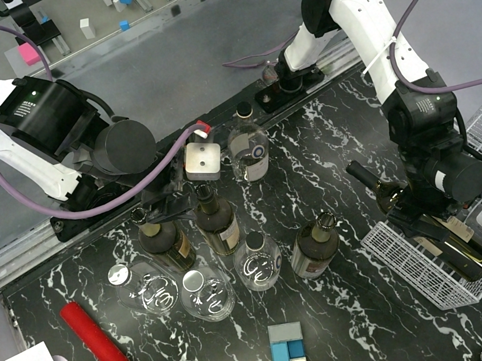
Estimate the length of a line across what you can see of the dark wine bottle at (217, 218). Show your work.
Physical size ≈ 7.2 cm
Edges: (198, 228), (233, 210)
Apparent size = √((233 - 198)² + (228 - 210)²) = 39 px
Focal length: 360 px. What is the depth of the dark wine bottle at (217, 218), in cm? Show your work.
Distance from the camera = focal length · physical size / apparent size = 360 · 7.2 / 39 = 66.5 cm
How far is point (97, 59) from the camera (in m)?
1.10
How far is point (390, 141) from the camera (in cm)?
90.3
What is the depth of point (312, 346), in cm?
72.2
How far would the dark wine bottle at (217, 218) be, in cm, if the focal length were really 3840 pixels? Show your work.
Distance from the camera = focal length · physical size / apparent size = 3840 · 7.2 / 39 = 708.9 cm
